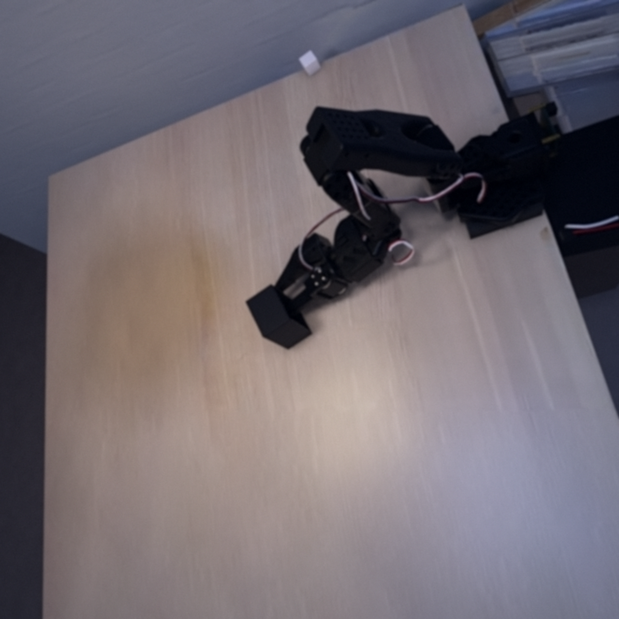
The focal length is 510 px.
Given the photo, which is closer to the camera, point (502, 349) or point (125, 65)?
point (502, 349)

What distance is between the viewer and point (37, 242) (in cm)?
117.9

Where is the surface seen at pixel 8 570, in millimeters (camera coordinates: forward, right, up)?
(1606, -939, -816)

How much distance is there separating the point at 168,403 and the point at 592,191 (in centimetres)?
55.6

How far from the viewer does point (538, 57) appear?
67.0 centimetres

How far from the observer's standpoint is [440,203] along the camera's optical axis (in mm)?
529

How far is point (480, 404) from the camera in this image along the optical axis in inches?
20.75

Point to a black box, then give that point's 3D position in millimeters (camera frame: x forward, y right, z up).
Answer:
(264, 311), at (568, -50, -2)

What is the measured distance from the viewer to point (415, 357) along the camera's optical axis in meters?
0.565

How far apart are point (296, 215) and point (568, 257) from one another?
567mm

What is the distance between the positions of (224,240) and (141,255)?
0.453ft

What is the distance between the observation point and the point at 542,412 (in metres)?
0.504

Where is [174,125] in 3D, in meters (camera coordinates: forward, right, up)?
(0.799, -0.210, 0.286)

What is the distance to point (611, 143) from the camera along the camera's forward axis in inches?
21.78

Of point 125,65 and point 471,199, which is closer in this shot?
point 471,199

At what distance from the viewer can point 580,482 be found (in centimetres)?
47.7

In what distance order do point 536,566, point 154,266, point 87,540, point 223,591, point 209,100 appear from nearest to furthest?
point 536,566, point 223,591, point 87,540, point 154,266, point 209,100

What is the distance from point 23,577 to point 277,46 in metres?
1.680
